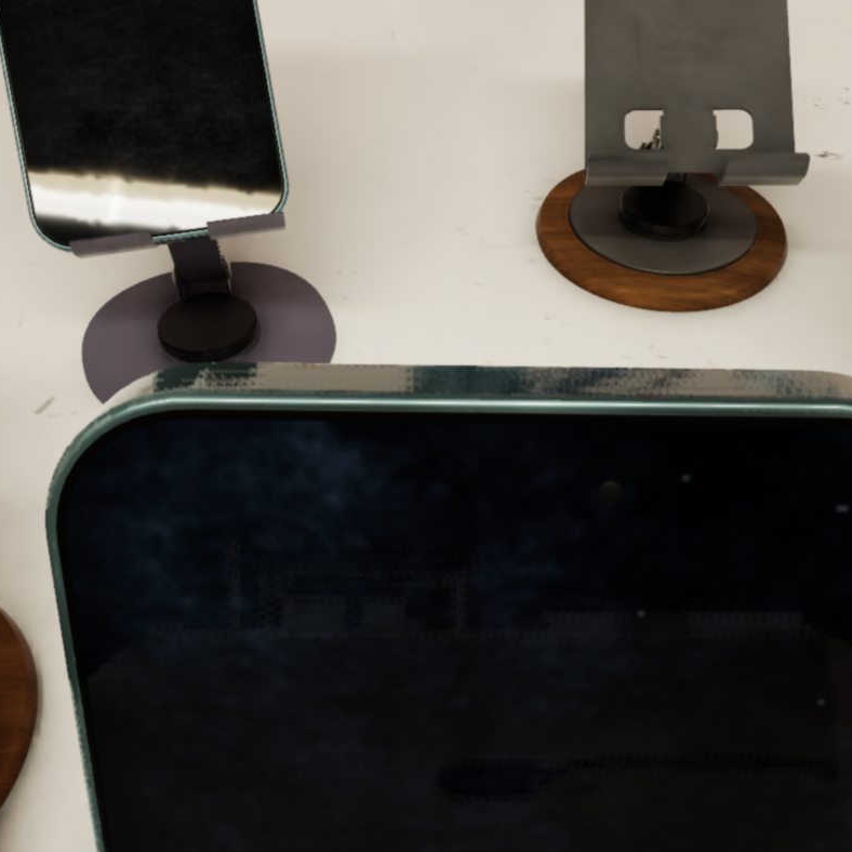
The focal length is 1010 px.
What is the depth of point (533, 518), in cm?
7.6
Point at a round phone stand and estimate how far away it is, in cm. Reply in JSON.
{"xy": [692, 224], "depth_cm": 37.0}
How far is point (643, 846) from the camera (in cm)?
8.7
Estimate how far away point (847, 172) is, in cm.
42.6
